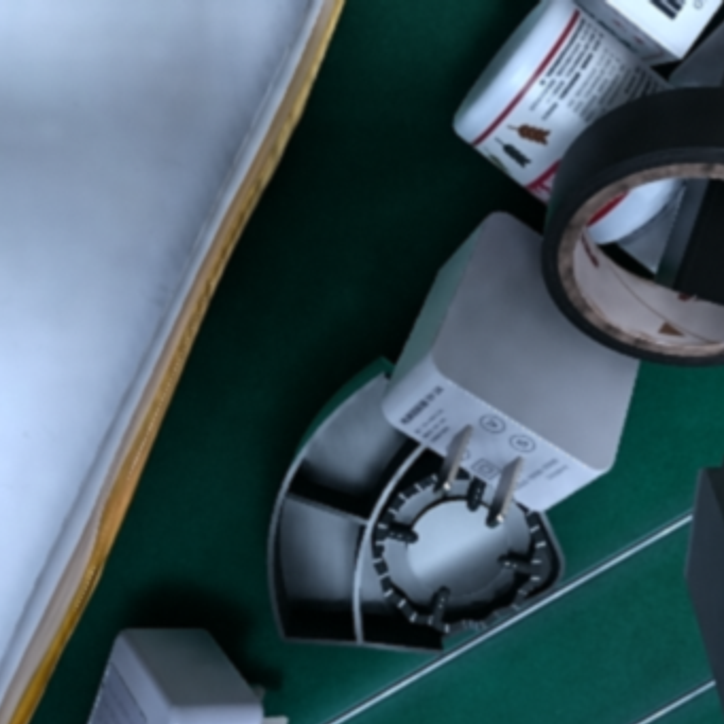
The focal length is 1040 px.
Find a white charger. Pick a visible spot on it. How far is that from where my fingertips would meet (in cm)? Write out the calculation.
Where the fingertips would meet: pixel (334, 512), depth ≈ 11.8 cm
White charger: pixel (478, 364), depth ≈ 20.8 cm
Ahead = object depth - fingertip depth = 20.8 - 11.8 = 9.0 cm
Right of the fingertips ≈ 2.1 cm
Down from the fingertips ≈ -1.8 cm
Total distance = √(ahead² + right² + down²) = √(9.0² + 2.1² + (-1.8)²) = 9.4 cm
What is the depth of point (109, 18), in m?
0.229
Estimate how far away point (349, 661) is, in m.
0.273
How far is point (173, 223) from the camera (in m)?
0.240
